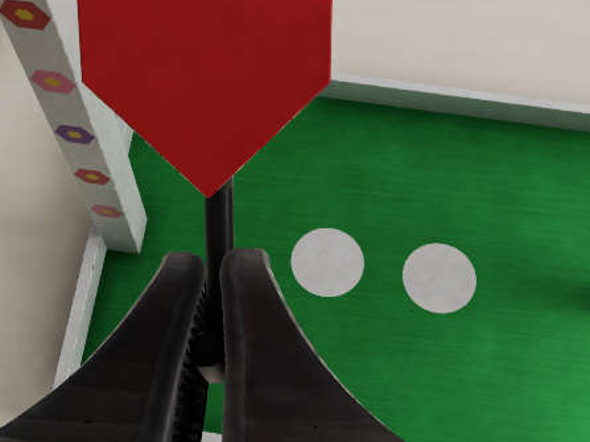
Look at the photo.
Verify: the spot at pixel (48, 56) has smaller depth from the camera than the spot at pixel (160, 115). Format: JSON
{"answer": false}
If I drew a straight line from the spot at pixel (25, 432) to the spot at pixel (160, 115), how long would it be, in cm? Format: JSON
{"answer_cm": 4.7}
Identify whichever of the spot at pixel (25, 432) and the spot at pixel (215, 207) lies farther from the camera. Format: JSON
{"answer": "spot at pixel (215, 207)"}
Camera-wise, the spot at pixel (44, 218) or the spot at pixel (269, 95), which is closer? Format: JSON
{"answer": "spot at pixel (269, 95)"}
From the spot at pixel (269, 95), how far is the spot at pixel (61, 362), in cm? Format: JSON
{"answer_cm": 22.9}
Please report the distance between the lens and the spot at pixel (61, 362). (in cm) Format: JSON
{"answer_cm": 31.4}
